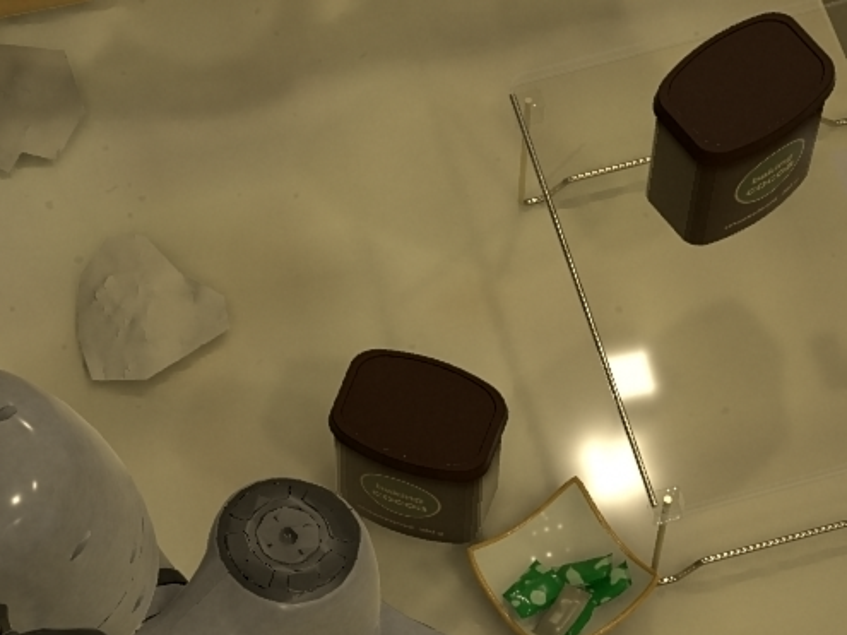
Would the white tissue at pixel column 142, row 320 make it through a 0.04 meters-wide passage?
No.

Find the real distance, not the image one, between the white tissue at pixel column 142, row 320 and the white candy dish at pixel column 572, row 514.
roughly 0.29 meters

